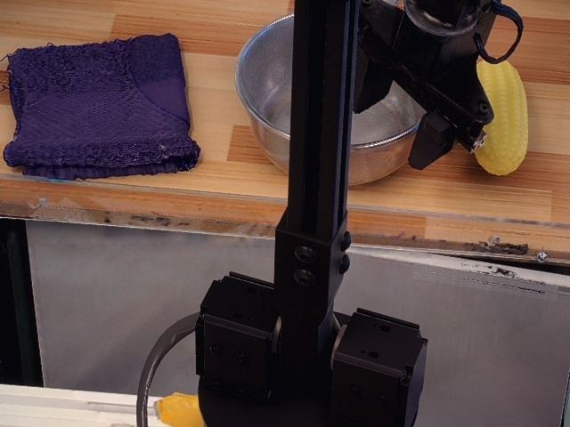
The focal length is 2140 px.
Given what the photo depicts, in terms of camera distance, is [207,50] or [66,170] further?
[207,50]

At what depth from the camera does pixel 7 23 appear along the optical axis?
4.216 ft

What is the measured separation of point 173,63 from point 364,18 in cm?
15.9

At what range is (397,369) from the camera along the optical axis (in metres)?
0.908

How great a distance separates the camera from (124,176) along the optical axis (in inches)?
47.07

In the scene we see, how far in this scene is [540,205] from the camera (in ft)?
3.888

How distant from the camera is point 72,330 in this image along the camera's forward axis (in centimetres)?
127.5

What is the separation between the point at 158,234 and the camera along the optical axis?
3.928 feet

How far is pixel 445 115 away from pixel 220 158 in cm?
15.1

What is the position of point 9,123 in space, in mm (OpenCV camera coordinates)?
(-158, -52, 1224)

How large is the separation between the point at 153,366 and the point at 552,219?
0.893 ft

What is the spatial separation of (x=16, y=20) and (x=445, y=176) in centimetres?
28.3

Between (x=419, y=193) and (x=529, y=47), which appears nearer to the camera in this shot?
(x=419, y=193)

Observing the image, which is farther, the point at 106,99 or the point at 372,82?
the point at 106,99

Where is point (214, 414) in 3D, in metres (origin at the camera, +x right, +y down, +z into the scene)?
(-0.031, 0.089, 0.948)

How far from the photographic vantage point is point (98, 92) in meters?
1.232

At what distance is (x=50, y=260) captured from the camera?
1.234m
